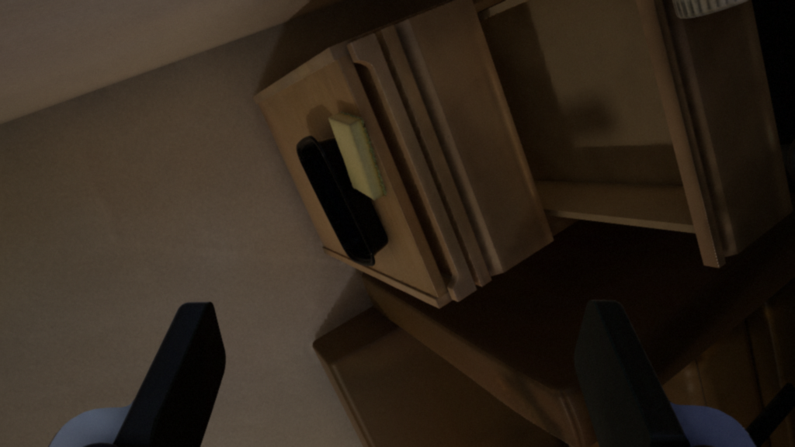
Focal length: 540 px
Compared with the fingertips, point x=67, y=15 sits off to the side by 26.5 cm to the left.
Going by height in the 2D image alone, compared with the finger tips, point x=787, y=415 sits lower.
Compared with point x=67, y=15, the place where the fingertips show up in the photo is lower.
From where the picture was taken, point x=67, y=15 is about 42.8 cm away.
